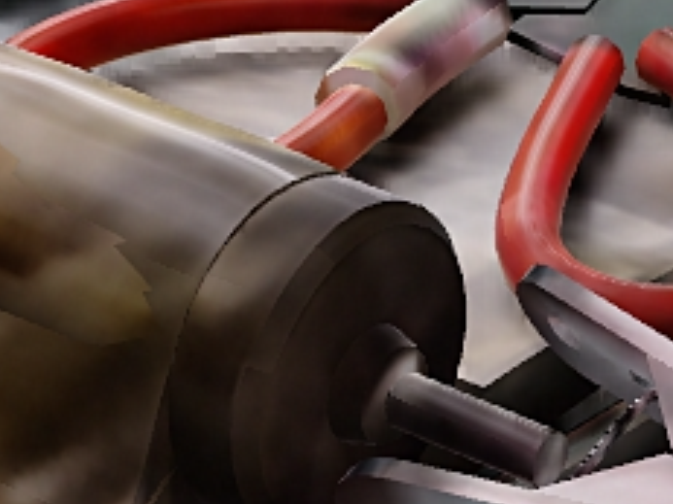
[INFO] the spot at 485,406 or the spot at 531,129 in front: spot at 485,406
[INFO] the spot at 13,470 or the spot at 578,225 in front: spot at 13,470
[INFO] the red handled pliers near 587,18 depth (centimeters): 60.4
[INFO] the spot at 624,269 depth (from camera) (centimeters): 54.8
